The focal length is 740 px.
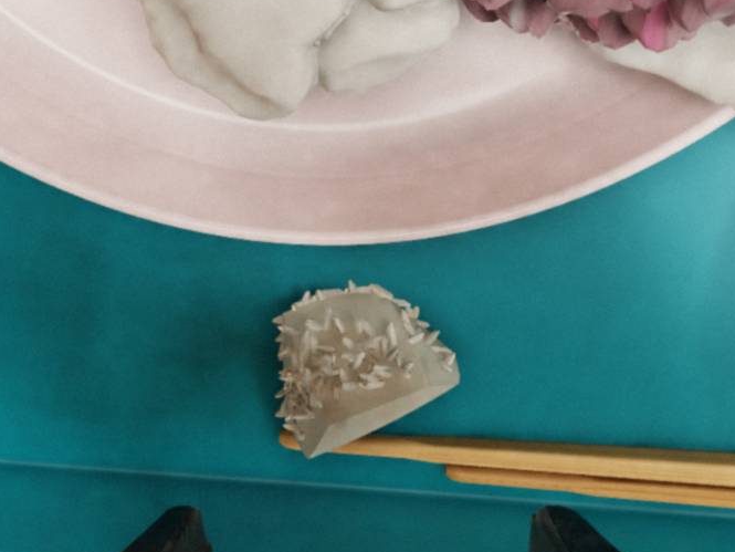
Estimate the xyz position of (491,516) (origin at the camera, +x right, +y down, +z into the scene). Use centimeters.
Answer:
(2.8, 5.4, 16.7)

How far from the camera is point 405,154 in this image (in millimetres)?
126

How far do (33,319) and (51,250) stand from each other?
0.016 meters

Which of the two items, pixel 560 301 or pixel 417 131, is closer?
pixel 417 131

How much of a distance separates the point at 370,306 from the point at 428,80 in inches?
1.76

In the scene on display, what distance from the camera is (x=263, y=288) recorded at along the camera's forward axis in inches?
5.70

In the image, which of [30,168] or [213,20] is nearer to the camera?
[213,20]

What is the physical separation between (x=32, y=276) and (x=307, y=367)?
0.057m

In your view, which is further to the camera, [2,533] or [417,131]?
[2,533]

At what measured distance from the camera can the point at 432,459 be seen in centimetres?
15.9

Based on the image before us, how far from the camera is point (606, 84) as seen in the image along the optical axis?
0.398ft

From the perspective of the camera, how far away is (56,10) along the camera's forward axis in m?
0.118

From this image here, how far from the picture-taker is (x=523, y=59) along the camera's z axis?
0.122 metres

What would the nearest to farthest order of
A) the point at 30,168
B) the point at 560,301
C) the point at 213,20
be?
the point at 213,20, the point at 30,168, the point at 560,301

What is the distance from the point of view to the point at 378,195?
11.9 centimetres

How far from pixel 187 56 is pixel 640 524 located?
14.2 cm

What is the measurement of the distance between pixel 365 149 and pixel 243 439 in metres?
0.072

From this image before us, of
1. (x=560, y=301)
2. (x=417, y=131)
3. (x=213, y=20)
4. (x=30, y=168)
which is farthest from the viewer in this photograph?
(x=560, y=301)

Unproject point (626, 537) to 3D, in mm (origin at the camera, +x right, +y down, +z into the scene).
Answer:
(58, 58, 168)

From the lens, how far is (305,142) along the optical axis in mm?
127

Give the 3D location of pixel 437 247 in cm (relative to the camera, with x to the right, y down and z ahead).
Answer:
(1.3, -0.6, 14.1)

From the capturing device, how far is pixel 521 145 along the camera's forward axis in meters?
0.121

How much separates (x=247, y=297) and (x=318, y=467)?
0.148 ft
